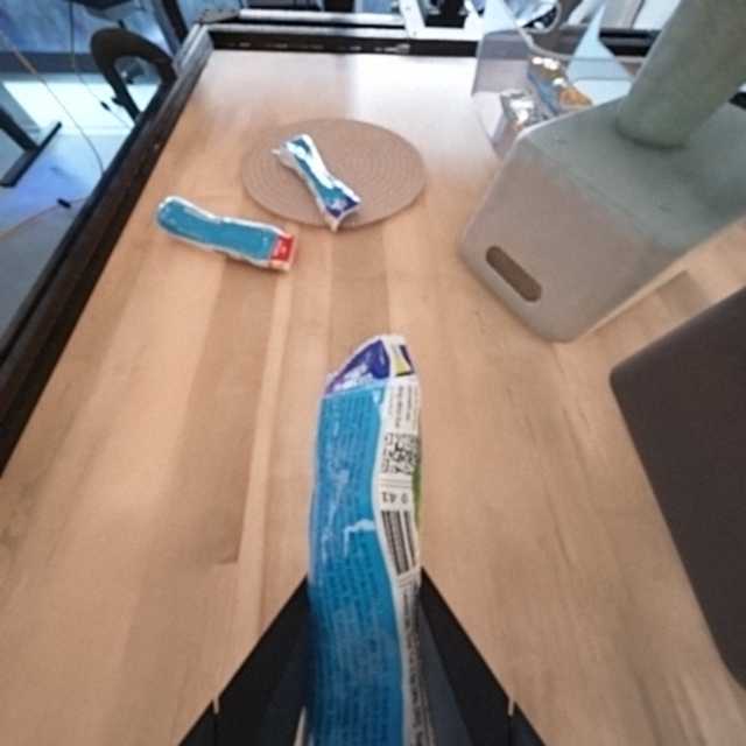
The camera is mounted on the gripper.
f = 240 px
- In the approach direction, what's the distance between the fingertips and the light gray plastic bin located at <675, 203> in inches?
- 3.0 inches
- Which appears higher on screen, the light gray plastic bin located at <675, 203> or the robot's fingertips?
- The light gray plastic bin located at <675, 203>
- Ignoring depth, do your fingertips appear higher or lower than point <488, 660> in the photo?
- Higher
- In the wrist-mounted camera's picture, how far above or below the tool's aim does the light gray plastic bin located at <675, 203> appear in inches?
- Up 5.8 inches
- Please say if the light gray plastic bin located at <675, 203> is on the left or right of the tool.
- Right
